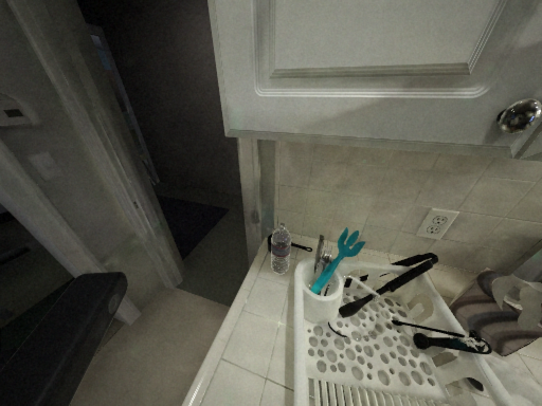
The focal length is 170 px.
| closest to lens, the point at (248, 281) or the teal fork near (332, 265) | teal fork near (332, 265) |
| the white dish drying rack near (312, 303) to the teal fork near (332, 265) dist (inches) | 4 |
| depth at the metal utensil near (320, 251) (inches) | 19 |
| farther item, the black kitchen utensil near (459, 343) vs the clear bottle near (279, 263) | clear bottle |
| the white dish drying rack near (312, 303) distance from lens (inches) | 17 |
